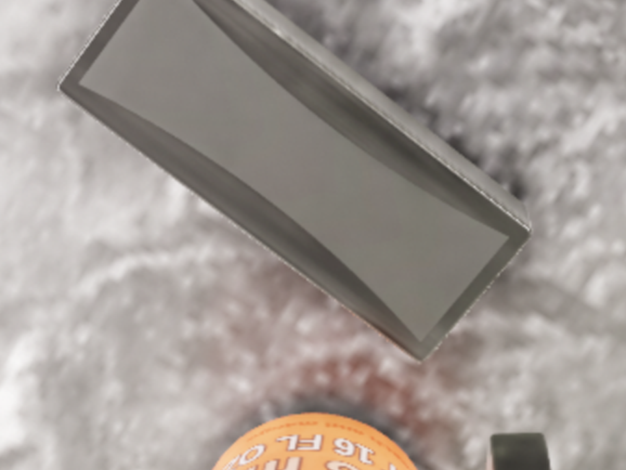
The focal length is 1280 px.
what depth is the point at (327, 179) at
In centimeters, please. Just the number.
32.0
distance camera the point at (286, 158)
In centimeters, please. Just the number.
32.0
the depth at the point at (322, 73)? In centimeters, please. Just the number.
31.3
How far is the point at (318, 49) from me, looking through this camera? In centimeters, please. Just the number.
32.8
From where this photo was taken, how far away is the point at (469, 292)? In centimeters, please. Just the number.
32.5
